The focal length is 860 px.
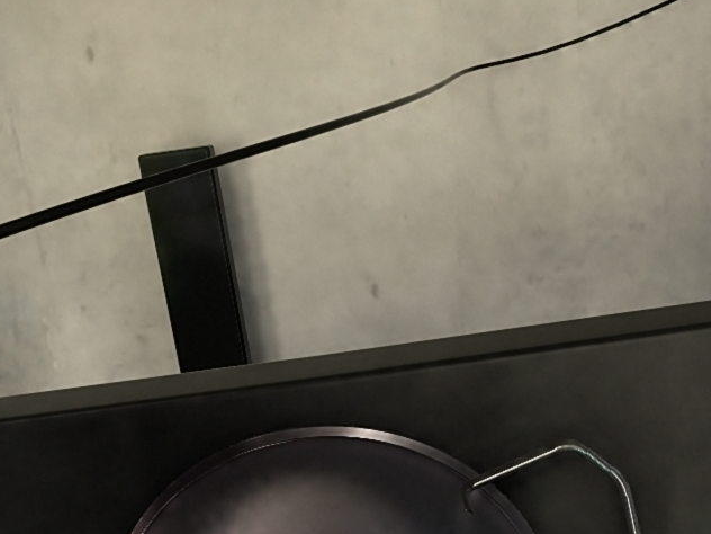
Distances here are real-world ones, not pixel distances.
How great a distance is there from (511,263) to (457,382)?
71.4cm

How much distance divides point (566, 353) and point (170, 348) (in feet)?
2.52

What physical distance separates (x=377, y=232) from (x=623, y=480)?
70.1 cm

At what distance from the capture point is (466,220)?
0.86 metres

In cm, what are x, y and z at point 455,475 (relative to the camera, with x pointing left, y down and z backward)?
(-2.0, 4.1, -17.1)

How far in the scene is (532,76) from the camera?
828mm

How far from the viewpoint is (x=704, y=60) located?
82.2cm

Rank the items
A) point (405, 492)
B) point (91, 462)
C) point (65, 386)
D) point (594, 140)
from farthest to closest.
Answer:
point (65, 386), point (594, 140), point (91, 462), point (405, 492)

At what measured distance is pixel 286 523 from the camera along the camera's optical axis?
0.14 metres

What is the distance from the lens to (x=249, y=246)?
87.1cm

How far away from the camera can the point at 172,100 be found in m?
0.84

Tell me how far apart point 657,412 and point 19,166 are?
31.52 inches

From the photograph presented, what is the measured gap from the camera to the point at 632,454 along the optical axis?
0.17 m

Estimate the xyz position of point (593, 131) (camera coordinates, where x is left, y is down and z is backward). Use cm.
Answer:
(-23.2, -13.2, -83.9)

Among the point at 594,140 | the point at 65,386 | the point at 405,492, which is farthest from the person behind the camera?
the point at 65,386

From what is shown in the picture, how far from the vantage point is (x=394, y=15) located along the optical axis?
0.82 m

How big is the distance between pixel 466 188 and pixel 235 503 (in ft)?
2.37

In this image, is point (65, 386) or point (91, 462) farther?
point (65, 386)

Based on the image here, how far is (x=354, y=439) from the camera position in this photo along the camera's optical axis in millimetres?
170

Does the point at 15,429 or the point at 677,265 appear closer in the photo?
the point at 15,429

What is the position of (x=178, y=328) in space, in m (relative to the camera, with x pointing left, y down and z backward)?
(0.175, 0.061, -0.853)

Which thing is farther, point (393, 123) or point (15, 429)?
point (393, 123)

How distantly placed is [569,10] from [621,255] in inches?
9.63
